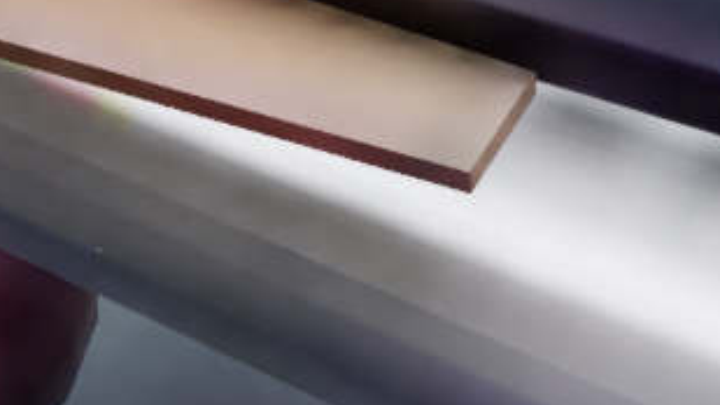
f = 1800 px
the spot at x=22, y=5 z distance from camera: 18.2 cm
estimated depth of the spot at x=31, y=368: 31.9 cm
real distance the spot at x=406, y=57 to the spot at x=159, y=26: 2.5 cm
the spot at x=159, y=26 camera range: 17.8 cm
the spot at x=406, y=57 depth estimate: 17.2 cm
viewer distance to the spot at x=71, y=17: 18.0 cm
